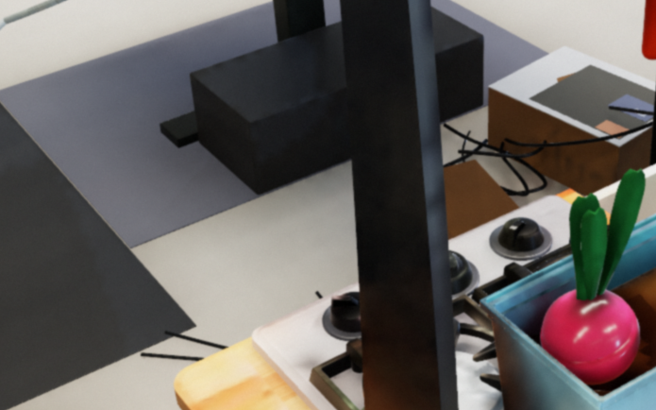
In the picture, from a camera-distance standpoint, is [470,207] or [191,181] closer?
[470,207]

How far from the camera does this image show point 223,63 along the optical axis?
7.134 ft

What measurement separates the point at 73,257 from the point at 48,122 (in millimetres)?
458

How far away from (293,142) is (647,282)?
1385 mm

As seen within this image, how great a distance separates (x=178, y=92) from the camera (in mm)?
2404

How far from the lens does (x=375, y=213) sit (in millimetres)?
604

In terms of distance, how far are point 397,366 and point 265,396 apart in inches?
9.46

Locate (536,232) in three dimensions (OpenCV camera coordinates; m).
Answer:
(0.164, 0.022, 0.959)

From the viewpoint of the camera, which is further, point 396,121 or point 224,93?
point 224,93

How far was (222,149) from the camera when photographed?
2147 millimetres

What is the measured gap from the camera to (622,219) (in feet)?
2.155

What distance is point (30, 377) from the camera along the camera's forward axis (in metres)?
1.738

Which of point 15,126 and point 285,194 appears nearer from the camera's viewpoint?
point 285,194

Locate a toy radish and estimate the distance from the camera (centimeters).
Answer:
(592, 325), 65.4 centimeters

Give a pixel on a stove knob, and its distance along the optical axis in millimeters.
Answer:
(521,239), 956 millimeters

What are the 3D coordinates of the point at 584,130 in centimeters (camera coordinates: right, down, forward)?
(41.2, -11.9, 196.1)

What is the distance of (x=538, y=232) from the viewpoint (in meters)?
0.961

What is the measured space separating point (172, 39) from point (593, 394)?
208.9cm

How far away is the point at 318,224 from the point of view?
2008 millimetres
